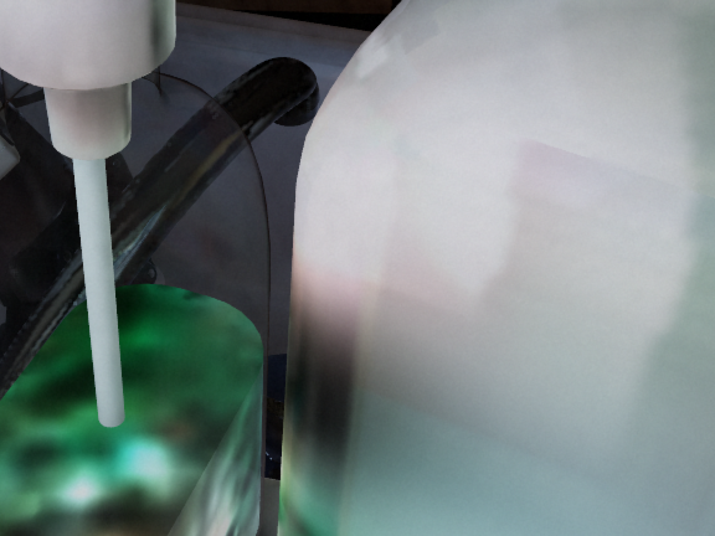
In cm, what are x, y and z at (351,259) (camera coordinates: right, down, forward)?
(-0.1, -0.1, 12.9)

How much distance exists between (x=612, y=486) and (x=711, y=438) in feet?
0.05

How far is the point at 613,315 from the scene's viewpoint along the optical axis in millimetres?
119

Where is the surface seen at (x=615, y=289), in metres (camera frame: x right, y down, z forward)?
(0.024, 0.002, 0.118)

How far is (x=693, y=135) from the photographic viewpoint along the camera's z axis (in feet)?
0.38

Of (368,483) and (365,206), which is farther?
(368,483)

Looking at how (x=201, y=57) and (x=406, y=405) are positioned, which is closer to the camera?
(x=406, y=405)

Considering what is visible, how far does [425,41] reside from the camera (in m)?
0.13

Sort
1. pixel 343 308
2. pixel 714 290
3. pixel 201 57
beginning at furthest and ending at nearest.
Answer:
pixel 201 57, pixel 343 308, pixel 714 290

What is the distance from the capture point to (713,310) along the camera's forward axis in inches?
4.52

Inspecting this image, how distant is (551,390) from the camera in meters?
0.13

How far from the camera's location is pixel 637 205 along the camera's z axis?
115 mm

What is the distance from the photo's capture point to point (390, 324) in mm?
132

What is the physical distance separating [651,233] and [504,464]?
3.6cm

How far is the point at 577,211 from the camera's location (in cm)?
11.6

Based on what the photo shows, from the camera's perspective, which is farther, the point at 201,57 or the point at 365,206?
the point at 201,57

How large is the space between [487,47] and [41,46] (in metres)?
0.05

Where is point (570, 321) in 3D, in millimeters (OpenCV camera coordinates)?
(20, 5, 122)

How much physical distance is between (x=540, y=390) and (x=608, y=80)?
32mm

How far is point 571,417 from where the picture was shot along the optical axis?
129mm

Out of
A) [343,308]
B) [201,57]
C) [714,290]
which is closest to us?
[714,290]

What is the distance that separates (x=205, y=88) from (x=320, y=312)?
709 millimetres
